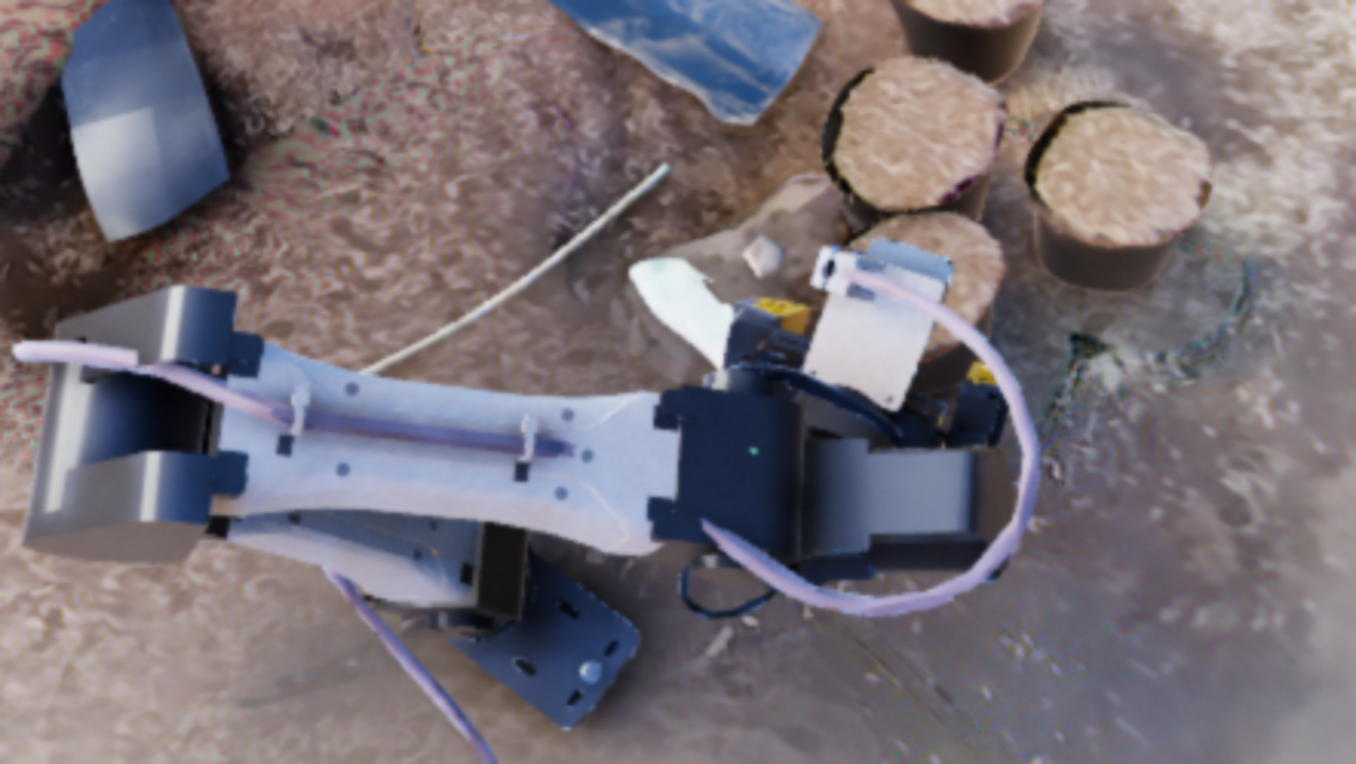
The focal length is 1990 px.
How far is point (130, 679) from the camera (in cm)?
116.2
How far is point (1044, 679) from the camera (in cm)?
117.0
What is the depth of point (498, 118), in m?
1.265
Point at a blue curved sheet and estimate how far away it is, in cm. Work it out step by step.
Pixel: (133, 179)
Endpoints: (71, 134), (205, 89)
Apparent size = sqrt((205 - 71)**2 + (134 - 89)**2) = 141 px
Physical size ~ 8.8 cm
Depth = focal length * physical size / apparent size = 1990 * 8.8 / 141 = 124.2 cm
